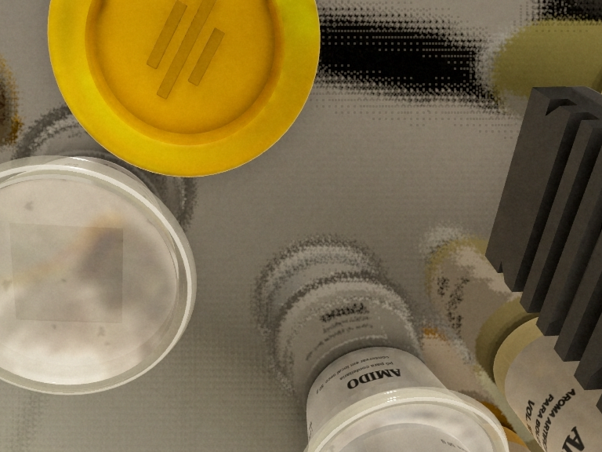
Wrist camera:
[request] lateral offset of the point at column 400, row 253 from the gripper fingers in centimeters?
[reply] 6.9 cm to the right.
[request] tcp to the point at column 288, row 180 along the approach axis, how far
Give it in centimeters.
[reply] 10.3 cm.
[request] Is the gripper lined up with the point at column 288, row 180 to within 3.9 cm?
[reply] No.
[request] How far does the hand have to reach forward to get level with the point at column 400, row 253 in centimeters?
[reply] 9.8 cm.
